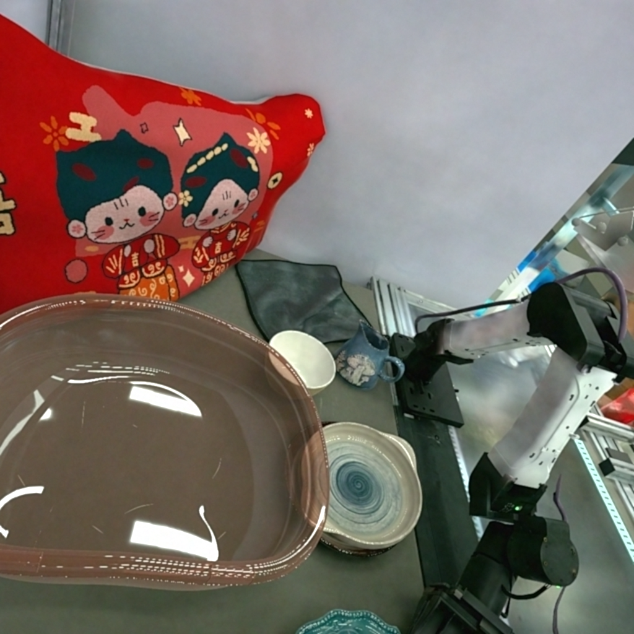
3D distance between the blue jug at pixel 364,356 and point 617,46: 71 cm
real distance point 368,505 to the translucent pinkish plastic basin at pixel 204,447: 25 cm
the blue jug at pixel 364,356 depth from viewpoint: 85 cm
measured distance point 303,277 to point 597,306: 59 cm
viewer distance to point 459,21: 82 cm
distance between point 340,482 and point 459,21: 78 cm
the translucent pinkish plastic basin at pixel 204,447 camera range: 66 cm
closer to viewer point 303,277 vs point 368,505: Point 368,505
